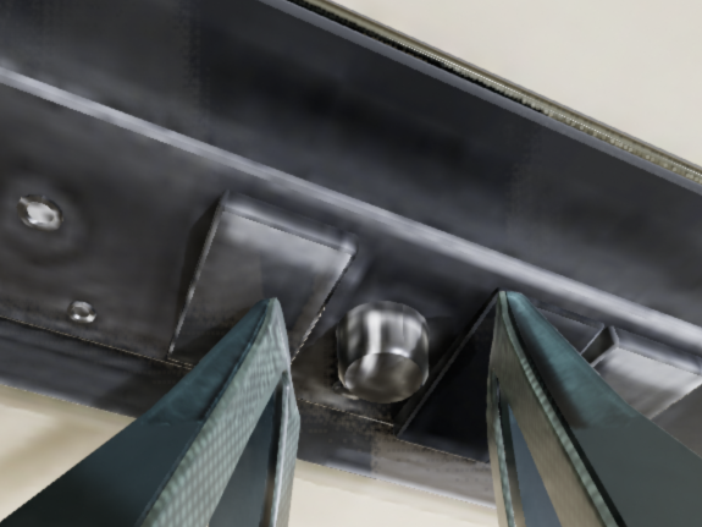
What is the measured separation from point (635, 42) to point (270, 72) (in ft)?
0.173

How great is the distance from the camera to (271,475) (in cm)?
9.6

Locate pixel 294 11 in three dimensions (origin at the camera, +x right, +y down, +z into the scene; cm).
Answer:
(-0.7, -3.3, 7.9)

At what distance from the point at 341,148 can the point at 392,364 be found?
3.8 centimetres

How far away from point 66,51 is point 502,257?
0.238 ft

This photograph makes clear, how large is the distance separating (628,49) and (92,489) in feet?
0.291

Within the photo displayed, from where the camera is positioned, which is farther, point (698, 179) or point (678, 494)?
point (698, 179)

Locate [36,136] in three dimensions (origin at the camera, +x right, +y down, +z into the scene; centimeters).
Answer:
(-4.6, -1.9, 9.0)

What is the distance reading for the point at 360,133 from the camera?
9.0 cm

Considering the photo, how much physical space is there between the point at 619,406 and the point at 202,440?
0.045 m

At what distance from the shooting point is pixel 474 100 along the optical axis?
0.282ft

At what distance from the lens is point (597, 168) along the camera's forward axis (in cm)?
9.2

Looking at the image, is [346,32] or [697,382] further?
[697,382]

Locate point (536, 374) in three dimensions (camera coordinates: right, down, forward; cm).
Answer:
(2.3, 1.4, 7.5)

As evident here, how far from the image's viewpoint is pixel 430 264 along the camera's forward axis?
0.103 meters

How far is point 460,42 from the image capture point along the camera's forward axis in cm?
8.8

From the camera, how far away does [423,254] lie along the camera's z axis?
10.2cm

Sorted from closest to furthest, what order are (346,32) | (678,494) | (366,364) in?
(678,494) → (346,32) → (366,364)

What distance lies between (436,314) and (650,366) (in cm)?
4.1

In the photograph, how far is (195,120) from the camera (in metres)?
0.089

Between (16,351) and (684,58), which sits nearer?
(684,58)

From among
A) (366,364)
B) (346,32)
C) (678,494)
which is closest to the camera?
(678,494)

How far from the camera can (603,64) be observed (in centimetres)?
9.0
